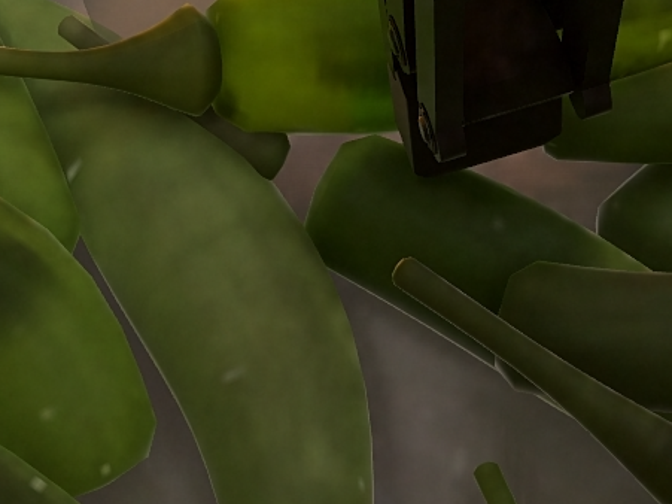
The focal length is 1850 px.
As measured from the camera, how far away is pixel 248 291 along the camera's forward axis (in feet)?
0.683

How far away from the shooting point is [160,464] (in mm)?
218

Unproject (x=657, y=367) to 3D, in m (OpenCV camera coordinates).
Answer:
(0.034, 0.012, 0.200)

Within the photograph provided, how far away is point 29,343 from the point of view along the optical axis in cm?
19.7

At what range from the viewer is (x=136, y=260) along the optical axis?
0.701 ft

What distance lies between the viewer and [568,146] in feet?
0.753

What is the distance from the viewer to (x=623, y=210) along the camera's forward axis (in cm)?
23.4

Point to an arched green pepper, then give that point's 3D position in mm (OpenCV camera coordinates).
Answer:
[36, 321], at (-32, 7, 198)

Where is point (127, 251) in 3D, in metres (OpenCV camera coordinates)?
(-0.024, 0.000, 0.215)

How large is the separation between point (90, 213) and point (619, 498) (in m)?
0.075

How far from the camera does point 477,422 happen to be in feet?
0.751

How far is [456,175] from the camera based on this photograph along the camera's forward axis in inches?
8.65
